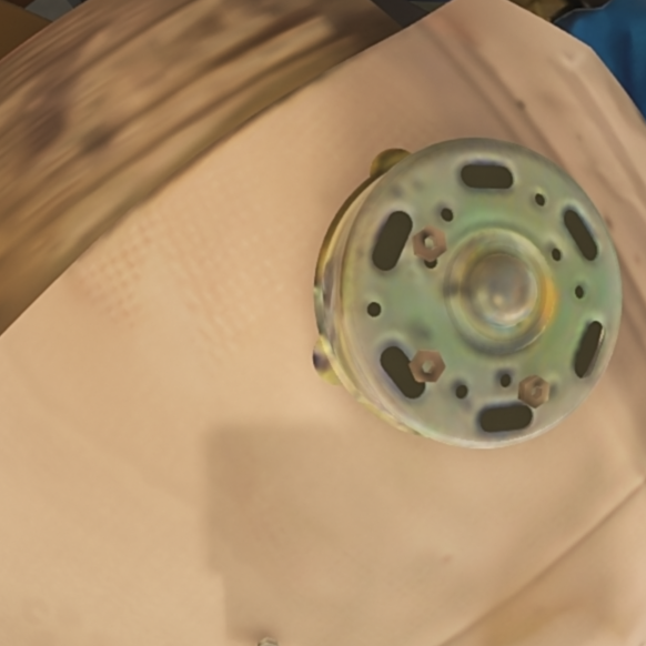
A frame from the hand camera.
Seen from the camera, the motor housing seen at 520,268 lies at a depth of 10.3 centimeters.
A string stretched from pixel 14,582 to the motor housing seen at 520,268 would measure 18.6 centimeters.
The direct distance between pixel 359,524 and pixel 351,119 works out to 12.1 centimeters.
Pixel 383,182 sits 10.7 centimeters from the camera.
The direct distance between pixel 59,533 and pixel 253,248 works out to 11.1 centimeters.
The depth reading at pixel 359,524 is 13.9 centimeters.
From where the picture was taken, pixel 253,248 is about 13.6 centimeters away.
